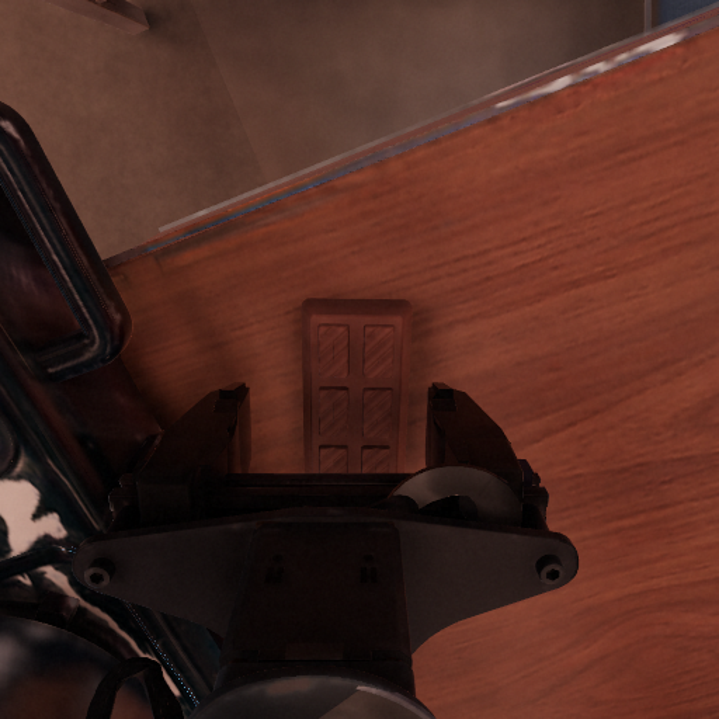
Say how far point [410, 524] is from the brown chocolate bar near [348, 423]. [metres]
0.077

If I drew a straight line from point [715, 486] to point [701, 245], how long would it be, in metres?
0.089

Estimate the real-world distance between point [507, 287] and point [27, 45]. [metres]
0.875

Find the distance between the brown chocolate bar near [348, 423] and the camera. [metres]
0.196

